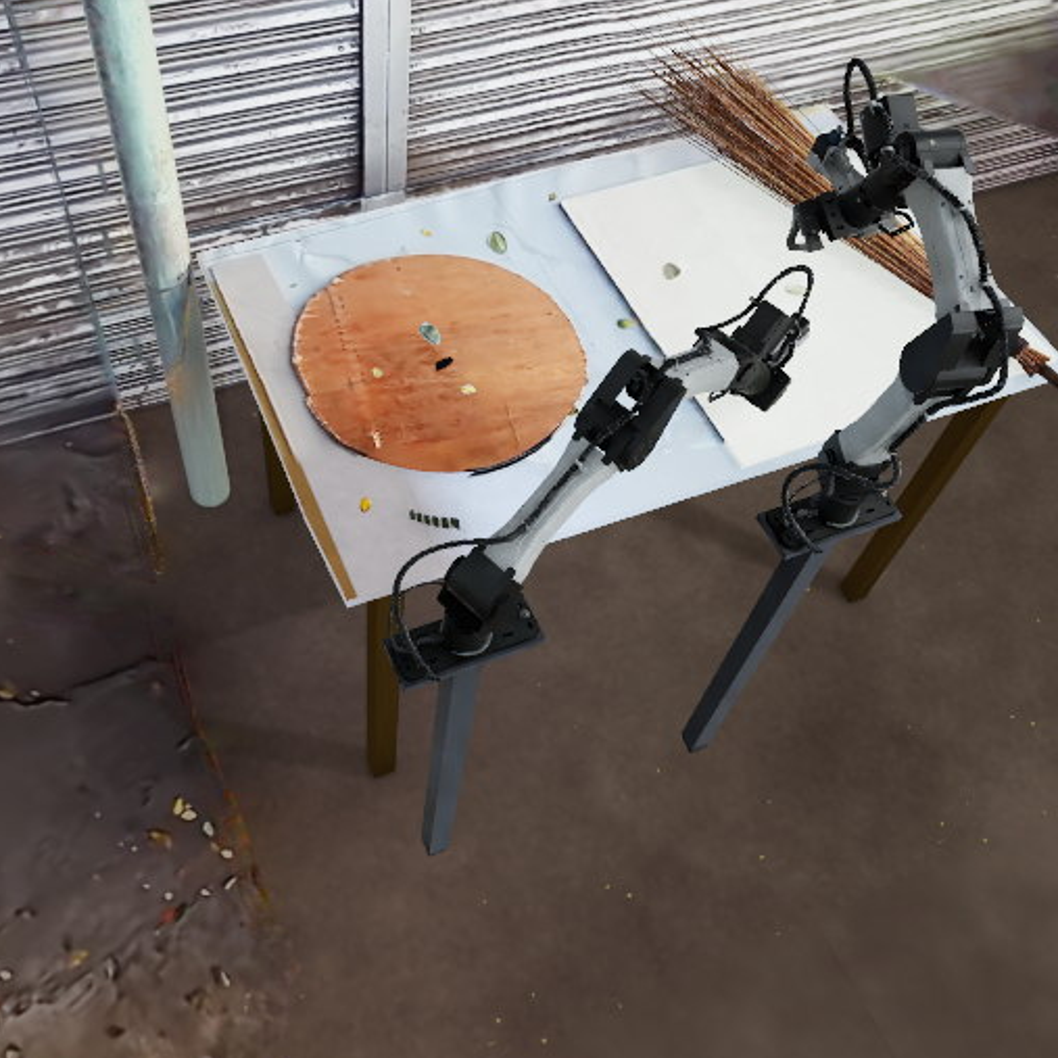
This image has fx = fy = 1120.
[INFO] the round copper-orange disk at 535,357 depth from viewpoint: 6.0 ft
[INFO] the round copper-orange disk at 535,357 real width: 1.6 ft
